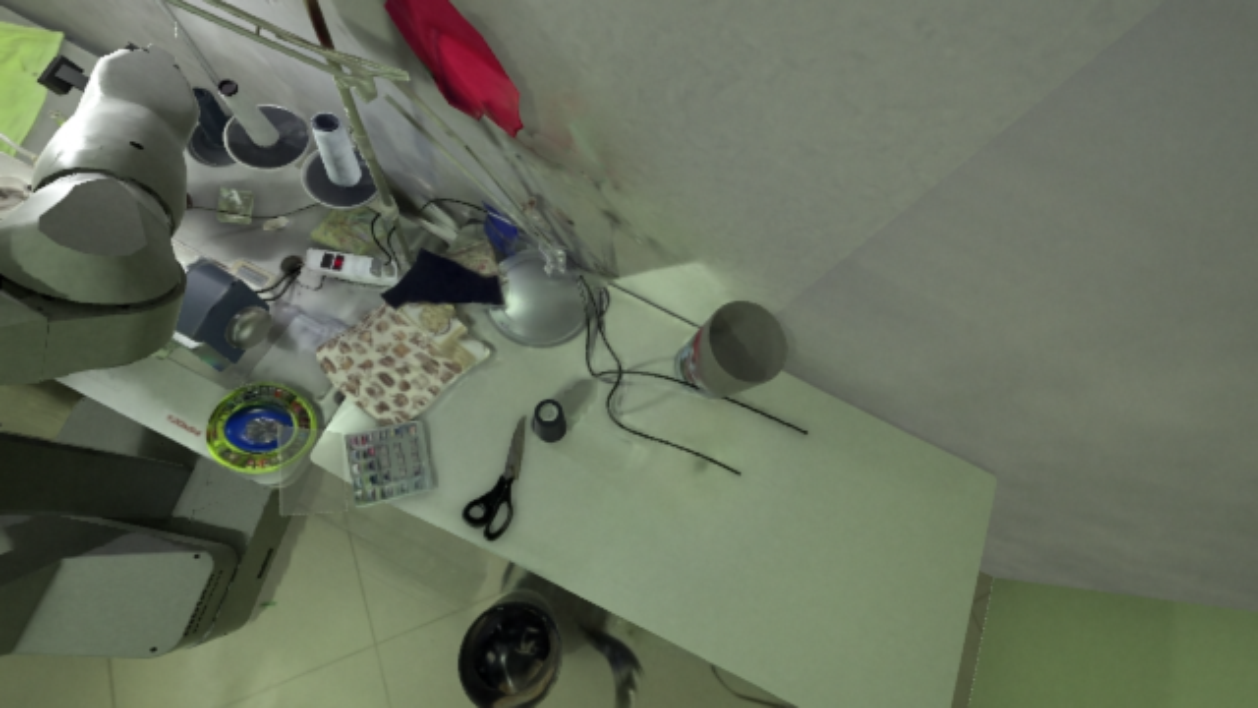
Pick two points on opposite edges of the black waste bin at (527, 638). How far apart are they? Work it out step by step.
Real size ≈ 23.9 cm
Edges: (459, 649), (561, 649)
Apparent size = 561 − 459 = 102 px
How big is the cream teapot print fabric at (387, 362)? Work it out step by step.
Real size ≈ 16.6 cm
Edges: (350, 400), (422, 328)
Apparent size = √((422 − 350)² + (400 − 328)²) = 102 px
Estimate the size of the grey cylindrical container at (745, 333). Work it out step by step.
Real size ≈ 19.4 cm
Edges: (697, 393), (773, 316)
Apparent size = √((773 − 697)² + (393 − 316)²) = 108 px
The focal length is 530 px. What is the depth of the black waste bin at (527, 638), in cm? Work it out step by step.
Depth = focal length × real size / apparent size = 530 × 23.9 / 102 = 124.2 cm
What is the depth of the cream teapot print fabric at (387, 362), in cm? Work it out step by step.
Depth = focal length × real size / apparent size = 530 × 16.6 / 102 = 86.3 cm
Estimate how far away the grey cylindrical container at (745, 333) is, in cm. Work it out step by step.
Depth = focal length × real size / apparent size = 530 × 19.4 / 108 = 95.2 cm
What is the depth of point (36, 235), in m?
0.371
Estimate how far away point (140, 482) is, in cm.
112.8
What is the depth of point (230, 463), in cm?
85.9
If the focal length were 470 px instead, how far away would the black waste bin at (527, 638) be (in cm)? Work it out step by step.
Depth = focal length × real size / apparent size = 470 × 23.9 / 102 = 110.1 cm
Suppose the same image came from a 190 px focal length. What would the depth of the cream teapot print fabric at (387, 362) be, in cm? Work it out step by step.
Depth = focal length × real size / apparent size = 190 × 16.6 / 102 = 30.9 cm
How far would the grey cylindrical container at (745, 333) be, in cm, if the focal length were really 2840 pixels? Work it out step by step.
Depth = focal length × real size / apparent size = 2840 × 19.4 / 108 = 510.1 cm
